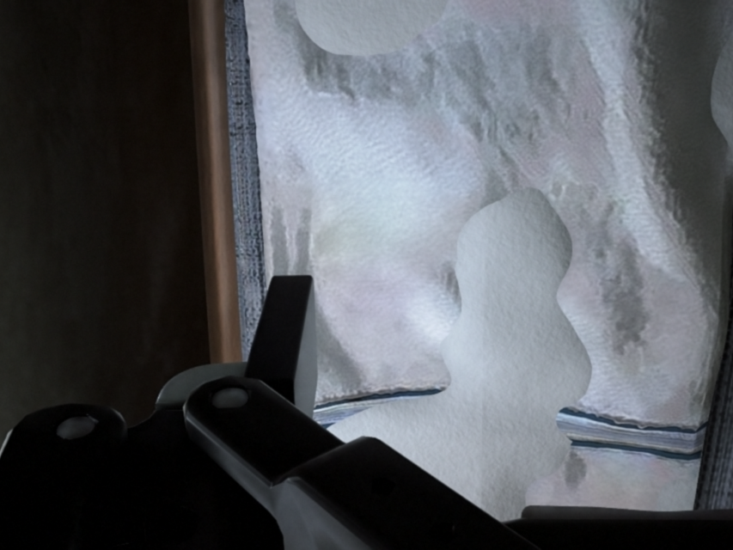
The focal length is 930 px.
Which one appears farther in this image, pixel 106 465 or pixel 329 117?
pixel 329 117

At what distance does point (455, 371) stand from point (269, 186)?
0.312 ft

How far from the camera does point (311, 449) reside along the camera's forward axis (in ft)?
0.346

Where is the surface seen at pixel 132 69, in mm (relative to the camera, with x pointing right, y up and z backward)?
(-116, 102, -459)

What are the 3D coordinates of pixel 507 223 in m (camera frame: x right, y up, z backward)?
(0.046, 0.017, -0.305)

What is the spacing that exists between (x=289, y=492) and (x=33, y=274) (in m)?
0.307

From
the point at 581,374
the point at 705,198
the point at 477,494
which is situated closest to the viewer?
the point at 705,198

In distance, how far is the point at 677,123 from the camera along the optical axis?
283 mm

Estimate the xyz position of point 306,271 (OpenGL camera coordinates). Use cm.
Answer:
(-2.1, 0.1, -32.3)

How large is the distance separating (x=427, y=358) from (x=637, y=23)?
13.6 cm

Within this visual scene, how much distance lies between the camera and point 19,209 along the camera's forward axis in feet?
1.179

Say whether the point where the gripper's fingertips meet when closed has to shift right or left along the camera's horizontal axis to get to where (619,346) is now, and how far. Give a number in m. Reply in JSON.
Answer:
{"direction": "right", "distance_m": 0.052}

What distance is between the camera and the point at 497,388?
33.4cm

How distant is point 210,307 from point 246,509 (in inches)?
9.46

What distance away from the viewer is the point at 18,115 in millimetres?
353

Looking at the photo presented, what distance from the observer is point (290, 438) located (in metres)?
0.108

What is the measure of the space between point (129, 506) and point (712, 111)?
233mm

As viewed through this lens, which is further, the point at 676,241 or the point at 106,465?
the point at 676,241

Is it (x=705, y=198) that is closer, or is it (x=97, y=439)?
(x=97, y=439)

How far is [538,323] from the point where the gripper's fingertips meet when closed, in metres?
0.149

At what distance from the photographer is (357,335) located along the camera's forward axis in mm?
331

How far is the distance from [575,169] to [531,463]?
11.6 centimetres

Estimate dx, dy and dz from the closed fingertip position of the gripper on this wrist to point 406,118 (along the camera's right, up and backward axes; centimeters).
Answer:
(-2.1, 5.4, -12.4)

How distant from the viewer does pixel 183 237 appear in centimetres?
55.7

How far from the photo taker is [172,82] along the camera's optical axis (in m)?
0.516

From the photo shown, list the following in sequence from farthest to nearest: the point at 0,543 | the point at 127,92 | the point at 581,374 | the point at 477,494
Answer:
the point at 127,92, the point at 477,494, the point at 581,374, the point at 0,543

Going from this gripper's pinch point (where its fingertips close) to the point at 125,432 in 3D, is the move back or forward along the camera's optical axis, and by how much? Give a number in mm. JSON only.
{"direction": "back", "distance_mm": 61}
